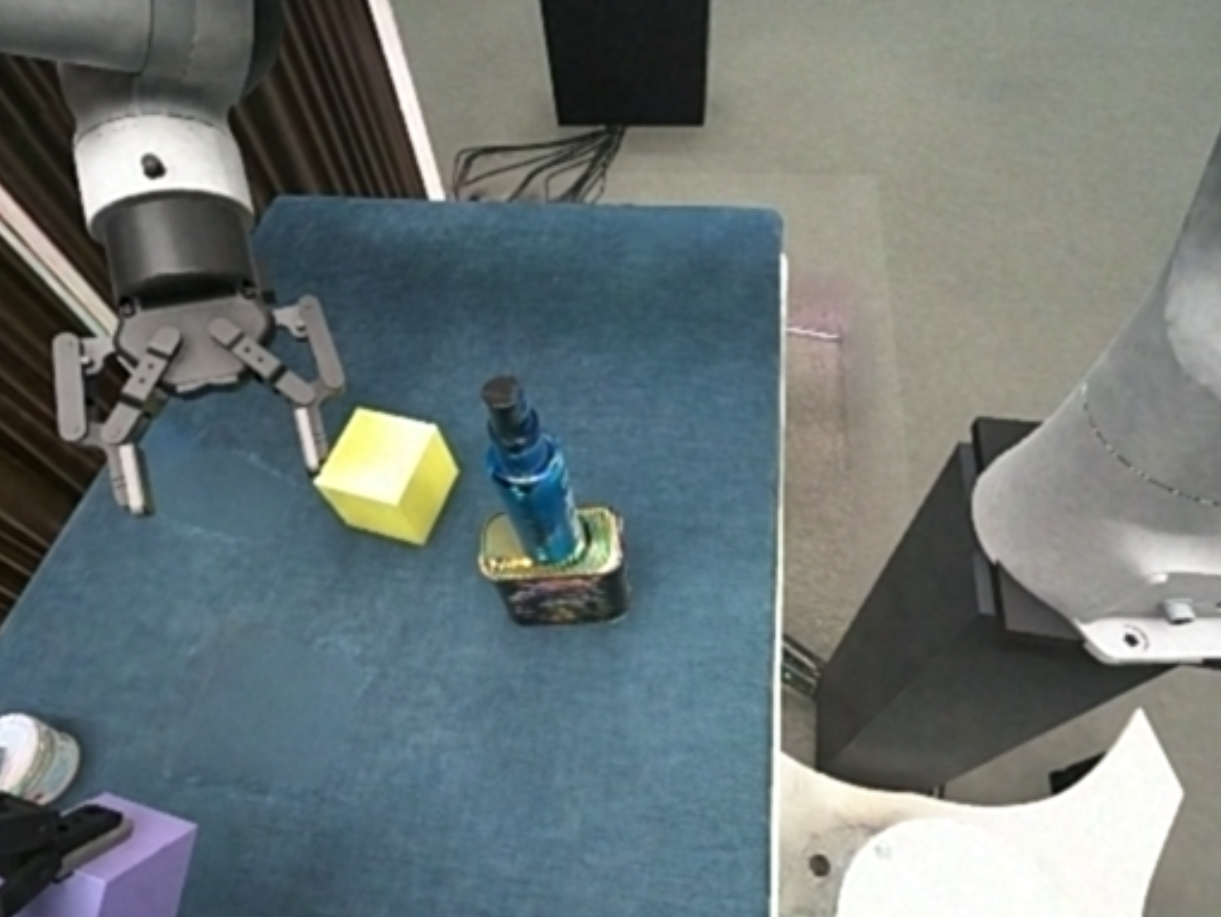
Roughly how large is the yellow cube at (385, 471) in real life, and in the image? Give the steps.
Actual span ≈ 9.6 cm
Edge pixels: (334, 447), (444, 499)
Span in pixels = sqrt((444 - 334)^2 + (499 - 447)^2) = 122 px
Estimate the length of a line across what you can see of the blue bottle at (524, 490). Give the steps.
Actual span ≈ 3.7 cm
Edge pixels: (500, 498), (567, 478)
Span in pixels = sqrt((567 - 500)^2 + (498 - 478)^2) = 70 px
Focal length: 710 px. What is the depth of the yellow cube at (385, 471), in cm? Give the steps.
Distance = focal length * actual span / span in pixels = 710 * 9.6 / 122 = 55.9 cm
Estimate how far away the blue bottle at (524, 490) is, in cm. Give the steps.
Distance = focal length * actual span / span in pixels = 710 * 3.7 / 70 = 37.5 cm
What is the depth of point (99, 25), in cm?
33.6
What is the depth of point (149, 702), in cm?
51.7
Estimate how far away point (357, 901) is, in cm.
43.1
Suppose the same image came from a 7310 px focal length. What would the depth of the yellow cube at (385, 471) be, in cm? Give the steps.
Distance = focal length * actual span / span in pixels = 7310 * 9.6 / 122 = 575.2 cm
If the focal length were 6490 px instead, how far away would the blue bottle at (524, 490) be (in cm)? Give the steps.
Distance = focal length * actual span / span in pixels = 6490 * 3.7 / 70 = 343.0 cm
